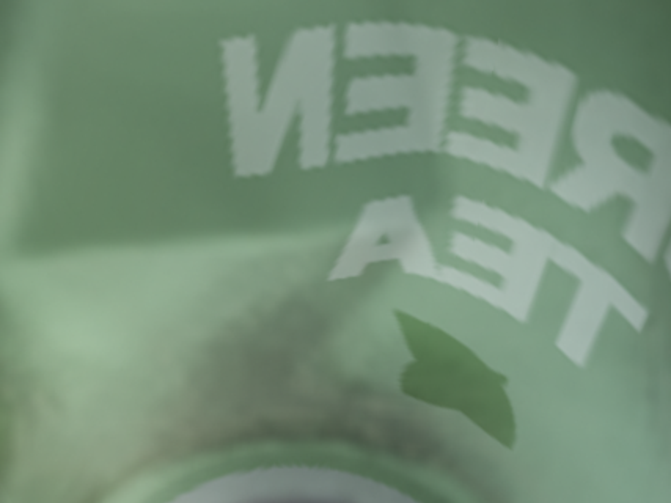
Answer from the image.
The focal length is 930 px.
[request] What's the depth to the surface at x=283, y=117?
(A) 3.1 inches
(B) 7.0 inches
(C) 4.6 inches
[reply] A
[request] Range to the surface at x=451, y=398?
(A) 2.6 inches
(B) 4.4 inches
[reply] B
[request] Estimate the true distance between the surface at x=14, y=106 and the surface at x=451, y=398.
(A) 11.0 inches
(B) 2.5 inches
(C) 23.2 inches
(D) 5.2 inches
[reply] B
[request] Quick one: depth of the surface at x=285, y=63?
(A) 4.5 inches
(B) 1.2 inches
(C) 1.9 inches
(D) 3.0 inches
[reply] D
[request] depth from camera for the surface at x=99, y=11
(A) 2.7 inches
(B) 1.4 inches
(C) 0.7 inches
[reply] A
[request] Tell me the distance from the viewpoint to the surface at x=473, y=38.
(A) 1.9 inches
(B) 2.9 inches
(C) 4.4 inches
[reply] B
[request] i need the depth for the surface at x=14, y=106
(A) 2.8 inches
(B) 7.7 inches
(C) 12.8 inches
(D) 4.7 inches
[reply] A
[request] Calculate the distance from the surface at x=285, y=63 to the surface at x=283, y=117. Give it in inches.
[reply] 0.2 inches
